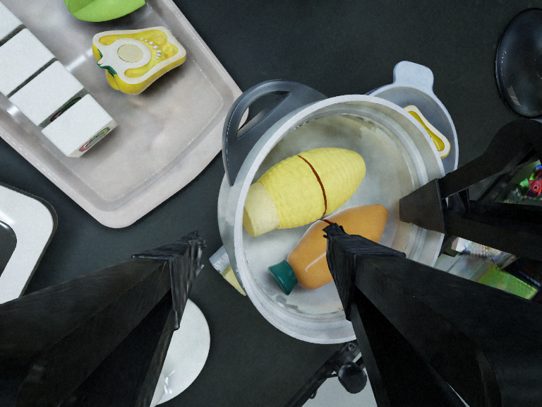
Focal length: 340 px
Input: At what distance from the camera does the spot at (104, 396) appear (inches)?
Output: 3.1 inches
Input: Give me the depth of the spot at (136, 111). Use inches.
Output: 10.2 inches
Input: is the spot at (354, 251) closer than 6 inches to the camera
Output: yes
Input: In this picture, how far from the camera is the spot at (163, 276) (inches)?
Output: 3.5 inches
Input: For this image, determine the depth of the spot at (18, 192). Use inches.
Output: 8.4 inches
